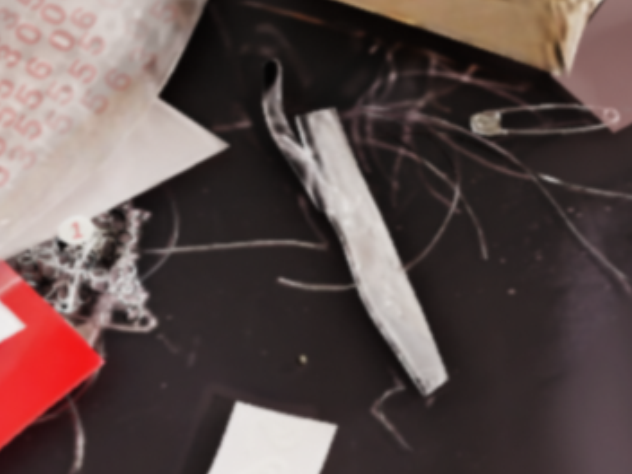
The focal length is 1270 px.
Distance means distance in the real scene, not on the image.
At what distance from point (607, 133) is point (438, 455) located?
9.5 centimetres

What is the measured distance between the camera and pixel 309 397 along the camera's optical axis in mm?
276

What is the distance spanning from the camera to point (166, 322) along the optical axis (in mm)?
286

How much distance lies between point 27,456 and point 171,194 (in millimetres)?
71

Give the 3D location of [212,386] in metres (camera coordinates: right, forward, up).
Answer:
(-0.022, 0.278, -0.033)

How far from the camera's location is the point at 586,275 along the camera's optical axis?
0.952 ft

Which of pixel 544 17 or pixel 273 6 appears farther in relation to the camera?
pixel 273 6

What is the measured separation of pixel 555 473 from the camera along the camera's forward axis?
0.870 feet

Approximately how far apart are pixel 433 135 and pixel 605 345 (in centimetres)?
6.8

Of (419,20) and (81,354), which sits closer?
(81,354)

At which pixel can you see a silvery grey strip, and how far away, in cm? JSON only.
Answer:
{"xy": [406, 329], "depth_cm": 27.8}

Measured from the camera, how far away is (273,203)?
302 millimetres

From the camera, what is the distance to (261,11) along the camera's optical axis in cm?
33.4

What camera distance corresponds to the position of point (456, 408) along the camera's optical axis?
27.4 cm

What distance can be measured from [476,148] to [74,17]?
0.104 meters

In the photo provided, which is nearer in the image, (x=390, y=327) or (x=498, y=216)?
(x=390, y=327)

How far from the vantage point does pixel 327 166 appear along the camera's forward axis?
0.985 feet

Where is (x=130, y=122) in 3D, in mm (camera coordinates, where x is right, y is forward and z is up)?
(-44, 308, 27)
